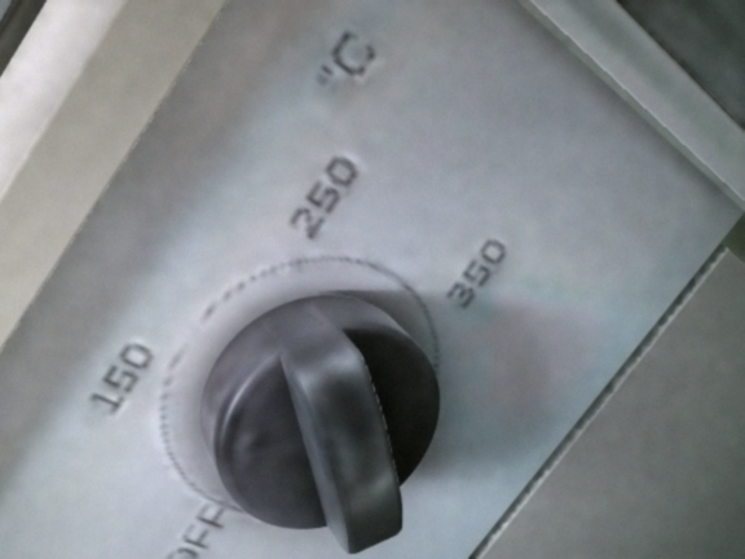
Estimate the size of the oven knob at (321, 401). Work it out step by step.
Physical span ≈ 4.1 cm
Edges: (279, 526), (357, 299)
Span in pixels = √((357 − 279)² + (526 − 299)²) = 240 px
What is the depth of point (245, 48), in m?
0.132
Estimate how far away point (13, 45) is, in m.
0.152
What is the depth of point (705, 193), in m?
0.172
